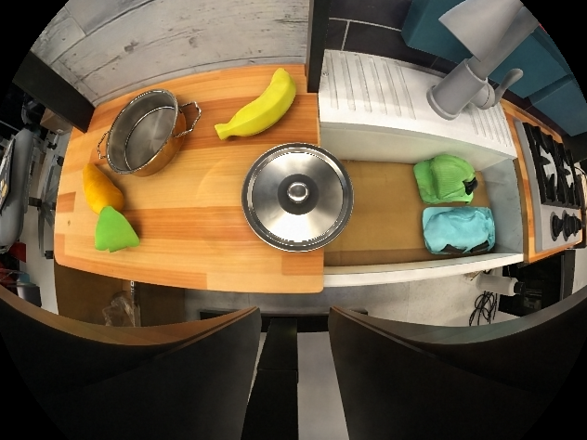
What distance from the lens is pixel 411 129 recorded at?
198mm

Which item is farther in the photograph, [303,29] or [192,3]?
[303,29]

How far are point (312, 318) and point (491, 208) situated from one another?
24.46 inches

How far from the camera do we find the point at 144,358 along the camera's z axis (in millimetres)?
18

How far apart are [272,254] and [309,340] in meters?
0.68

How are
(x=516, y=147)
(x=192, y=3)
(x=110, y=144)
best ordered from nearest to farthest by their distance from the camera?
(x=192, y=3), (x=110, y=144), (x=516, y=147)

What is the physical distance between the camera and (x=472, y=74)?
127 mm

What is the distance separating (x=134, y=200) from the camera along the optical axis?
19.1 centimetres

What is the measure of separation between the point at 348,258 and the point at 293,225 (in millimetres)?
114

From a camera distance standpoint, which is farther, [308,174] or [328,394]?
[328,394]

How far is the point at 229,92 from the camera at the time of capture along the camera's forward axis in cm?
20.2

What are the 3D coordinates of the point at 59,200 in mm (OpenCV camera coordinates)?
(-357, -29, 192)

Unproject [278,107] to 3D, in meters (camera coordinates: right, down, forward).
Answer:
(-0.014, -0.100, 0.175)

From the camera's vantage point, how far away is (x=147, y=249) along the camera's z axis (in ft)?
0.61

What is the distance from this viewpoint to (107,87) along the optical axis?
18.1 centimetres

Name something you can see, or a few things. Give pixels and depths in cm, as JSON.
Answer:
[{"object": "silver pot lid", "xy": [293, 210], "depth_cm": 18.4}, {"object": "carrot", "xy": [99, 201], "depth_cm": 15.4}]

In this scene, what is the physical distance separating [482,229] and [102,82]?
0.59 m

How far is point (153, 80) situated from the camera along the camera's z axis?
0.20 m
